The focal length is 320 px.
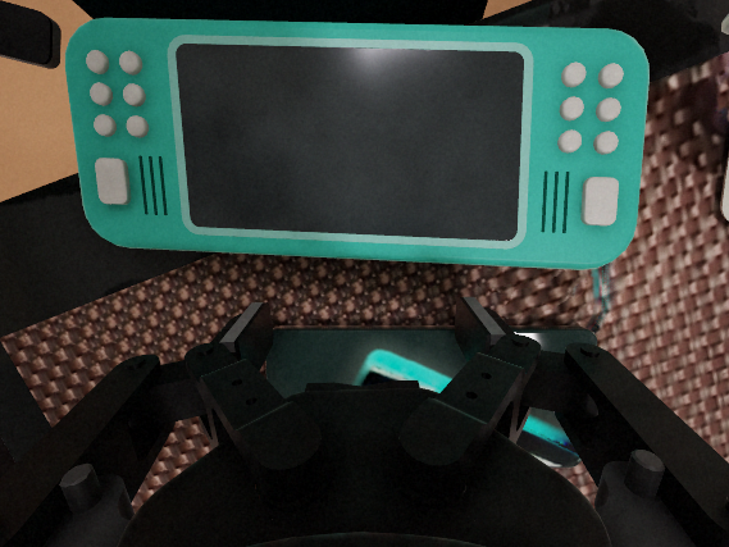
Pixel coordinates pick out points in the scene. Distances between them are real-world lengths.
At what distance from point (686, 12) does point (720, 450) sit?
0.214 m

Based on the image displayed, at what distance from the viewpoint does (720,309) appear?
0.512 feet

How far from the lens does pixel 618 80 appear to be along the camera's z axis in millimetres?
113

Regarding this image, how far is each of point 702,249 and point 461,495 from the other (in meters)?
0.179

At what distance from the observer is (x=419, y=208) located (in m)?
0.124

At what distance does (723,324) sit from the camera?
15.7cm

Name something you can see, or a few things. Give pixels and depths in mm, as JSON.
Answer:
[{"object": "turquoise game console", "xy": [413, 172], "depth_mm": 122}]

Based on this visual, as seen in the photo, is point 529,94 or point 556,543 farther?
point 529,94

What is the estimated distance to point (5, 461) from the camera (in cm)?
23.6

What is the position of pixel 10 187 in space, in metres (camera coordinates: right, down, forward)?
(-1.035, -0.251, 0.947)

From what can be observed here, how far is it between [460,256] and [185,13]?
384 millimetres

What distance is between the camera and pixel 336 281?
16.0cm

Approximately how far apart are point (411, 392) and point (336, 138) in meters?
0.093

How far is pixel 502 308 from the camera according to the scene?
0.160 m

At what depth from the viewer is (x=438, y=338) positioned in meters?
0.154

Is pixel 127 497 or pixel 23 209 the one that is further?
pixel 23 209

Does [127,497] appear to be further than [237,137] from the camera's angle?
No

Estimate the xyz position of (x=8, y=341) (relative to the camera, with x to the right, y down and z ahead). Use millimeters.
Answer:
(-188, 36, 171)
